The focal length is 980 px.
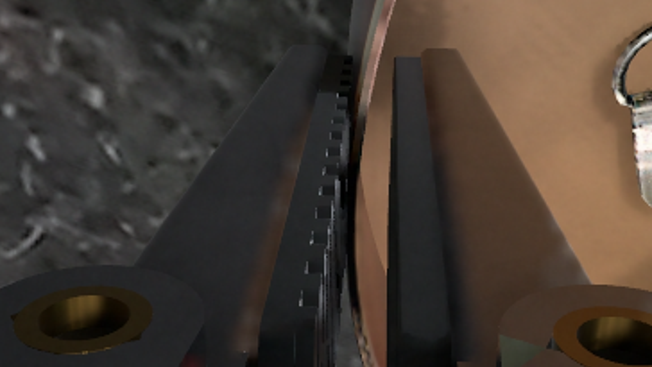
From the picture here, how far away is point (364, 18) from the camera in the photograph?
9.9cm

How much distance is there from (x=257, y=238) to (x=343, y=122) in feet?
0.094

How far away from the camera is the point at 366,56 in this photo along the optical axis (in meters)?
0.092

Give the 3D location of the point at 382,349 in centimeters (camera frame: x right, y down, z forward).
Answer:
(0.7, 2.2, 12.7)

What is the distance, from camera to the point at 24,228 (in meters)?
0.180

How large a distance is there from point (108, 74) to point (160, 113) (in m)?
0.011

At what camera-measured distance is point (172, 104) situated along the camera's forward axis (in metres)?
0.162

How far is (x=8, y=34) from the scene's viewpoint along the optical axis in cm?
15.6

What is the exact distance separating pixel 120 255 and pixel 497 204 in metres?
0.127

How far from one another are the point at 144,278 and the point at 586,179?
97 mm

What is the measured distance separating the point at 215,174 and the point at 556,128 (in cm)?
6.8

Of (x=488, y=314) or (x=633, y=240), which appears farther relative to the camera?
(x=633, y=240)

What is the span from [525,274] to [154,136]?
0.117 meters

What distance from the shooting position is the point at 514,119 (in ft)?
0.419

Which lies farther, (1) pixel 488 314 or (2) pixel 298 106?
(2) pixel 298 106

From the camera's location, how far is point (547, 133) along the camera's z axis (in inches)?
5.07

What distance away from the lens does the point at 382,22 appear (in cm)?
9.0

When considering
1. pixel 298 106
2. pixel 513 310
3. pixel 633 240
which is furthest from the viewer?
pixel 633 240

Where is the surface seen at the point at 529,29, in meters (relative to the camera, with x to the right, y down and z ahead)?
(0.025, -0.019, 0.120)

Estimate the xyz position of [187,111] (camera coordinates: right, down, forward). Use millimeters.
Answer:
(-23, -12, 163)

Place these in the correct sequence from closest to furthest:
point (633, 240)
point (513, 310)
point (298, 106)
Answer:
point (513, 310) < point (298, 106) < point (633, 240)

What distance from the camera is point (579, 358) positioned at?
40 millimetres
